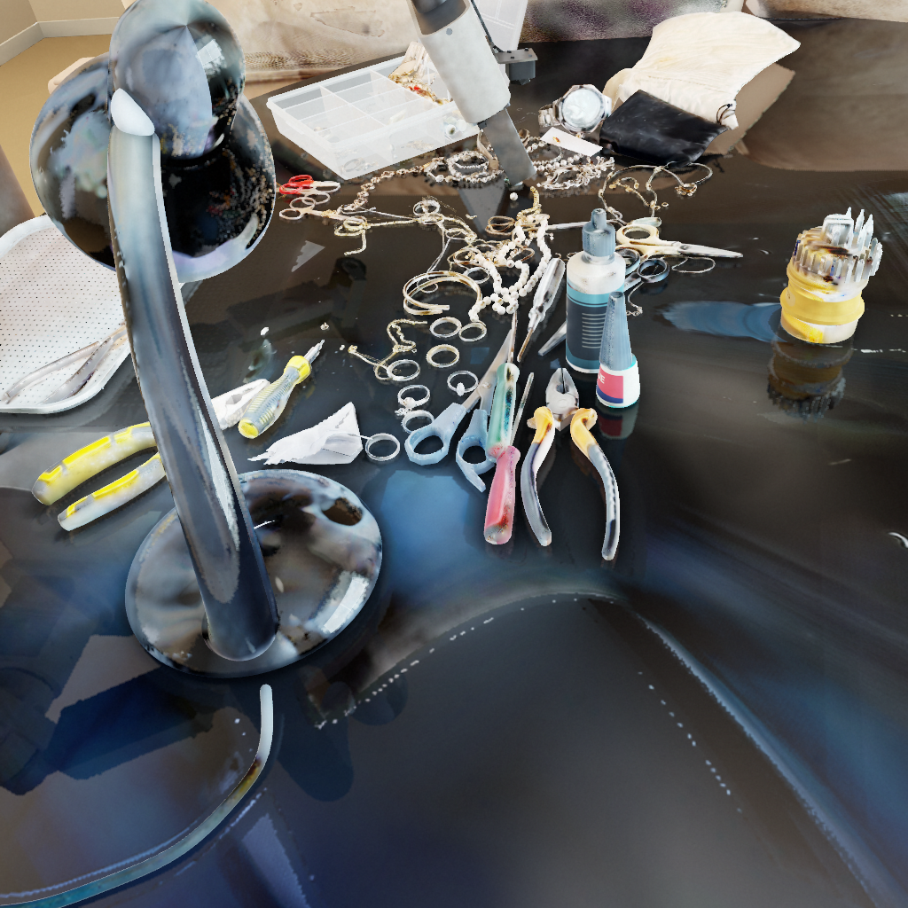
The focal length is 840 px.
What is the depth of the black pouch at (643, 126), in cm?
87.0
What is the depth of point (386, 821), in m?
0.383
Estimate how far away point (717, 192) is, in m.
0.781
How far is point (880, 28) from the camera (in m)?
1.045
